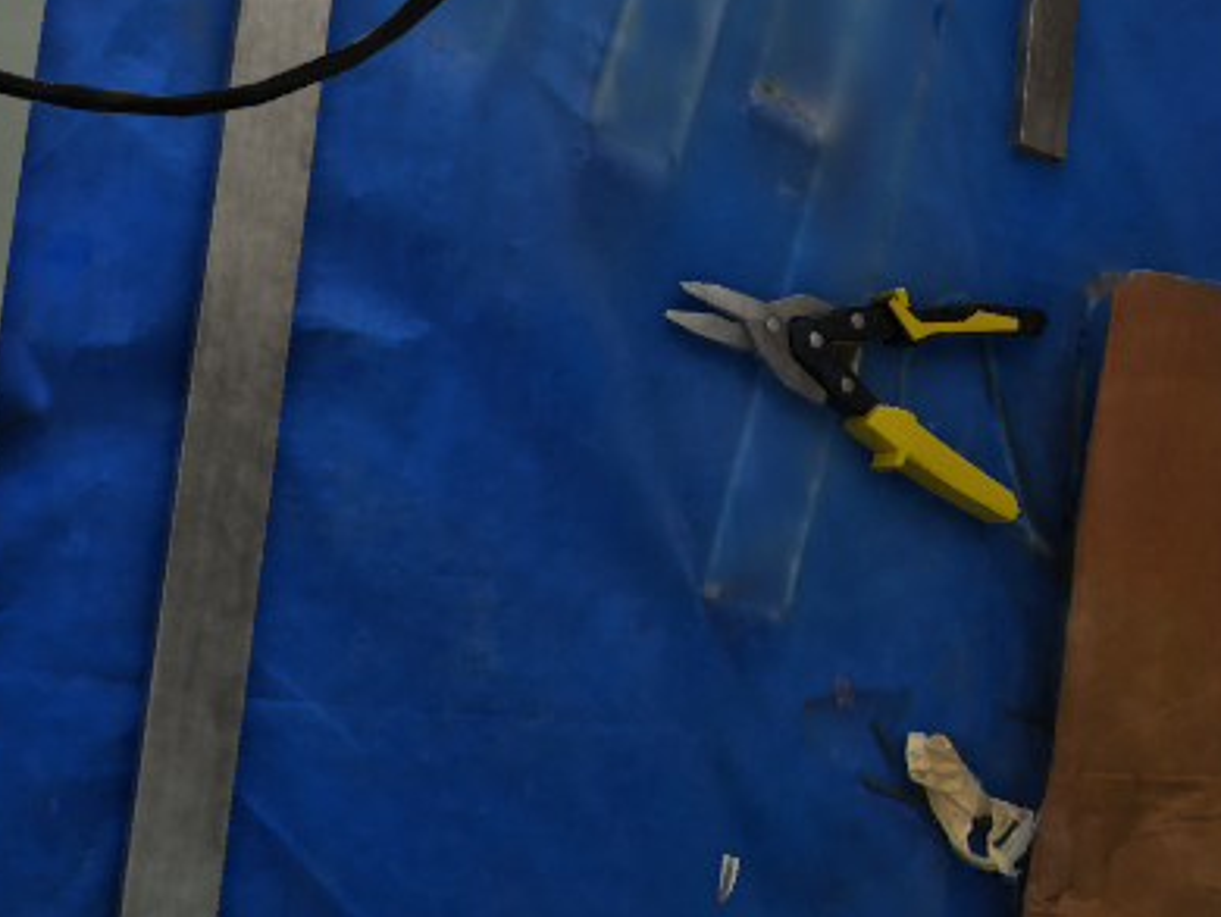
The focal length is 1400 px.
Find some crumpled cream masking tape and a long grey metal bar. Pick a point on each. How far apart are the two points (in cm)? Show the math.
Crumpled cream masking tape: pixel (975, 821), depth ≈ 80.0 cm
Long grey metal bar: pixel (270, 233), depth ≈ 59.6 cm
Offset across the image ≈ 45.0 cm
Depth offset = 80.0 − 59.6 = 20.4 cm
Total distance = √(offset across the image² + depth offset²) = √(45.0² + 20.4²) = 49.4 cm
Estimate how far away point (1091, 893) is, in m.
0.800
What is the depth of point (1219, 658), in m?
0.839
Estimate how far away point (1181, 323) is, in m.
0.834
